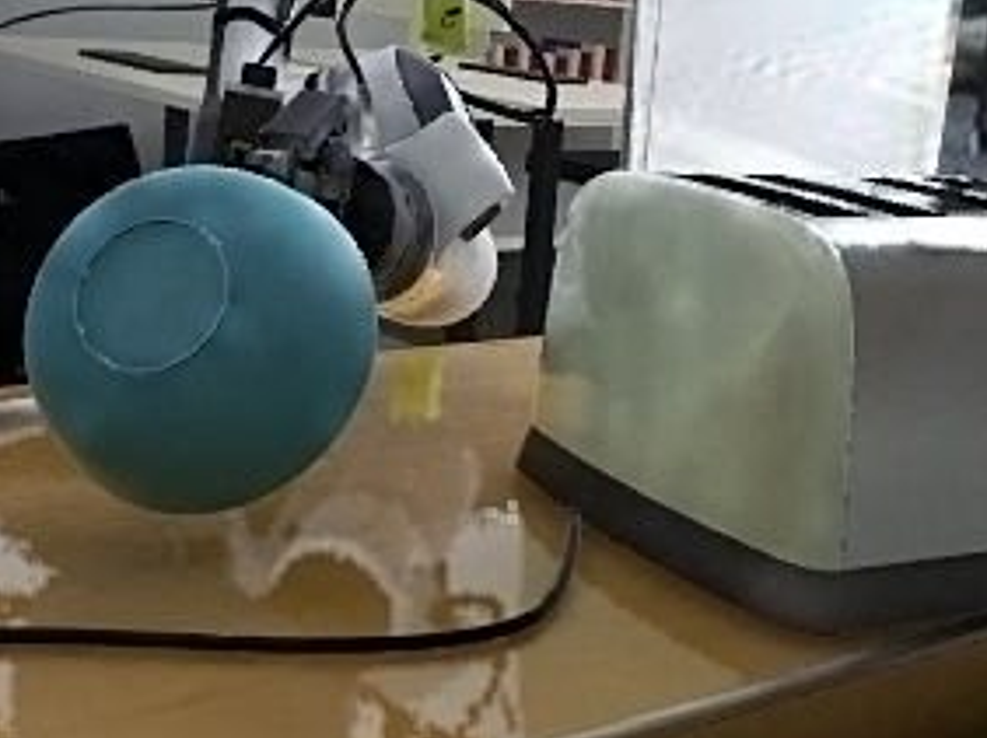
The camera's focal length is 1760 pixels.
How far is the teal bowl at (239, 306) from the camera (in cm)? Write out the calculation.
Physical size ≈ 16.3 cm
Opposite edges: (73, 463), (326, 210)
Size in the image = sqrt((326 - 73)^2 + (463 - 210)^2) = 358 px
Distance = focal length * physical size / size in the image = 1760 * 16.3 / 358 = 80.1 cm
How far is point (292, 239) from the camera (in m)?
0.800
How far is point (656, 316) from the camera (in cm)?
85.6
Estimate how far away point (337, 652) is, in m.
0.705
